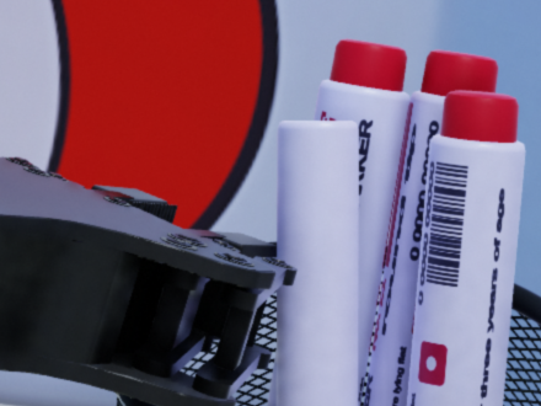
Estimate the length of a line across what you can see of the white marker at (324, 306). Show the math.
True span ≈ 1.4 cm
Endpoints: (276, 306), (357, 306)
Span in pixels = 357 − 276 = 81 px
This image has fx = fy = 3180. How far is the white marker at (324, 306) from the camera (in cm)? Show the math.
Distance = focal length × true span ÷ span in pixels = 3180 × 1.4 ÷ 81 = 55.0 cm
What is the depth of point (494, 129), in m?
0.56
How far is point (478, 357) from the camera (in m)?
0.56
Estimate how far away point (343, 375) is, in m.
0.56
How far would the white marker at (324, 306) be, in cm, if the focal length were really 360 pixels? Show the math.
Distance = focal length × true span ÷ span in pixels = 360 × 1.4 ÷ 81 = 6.2 cm
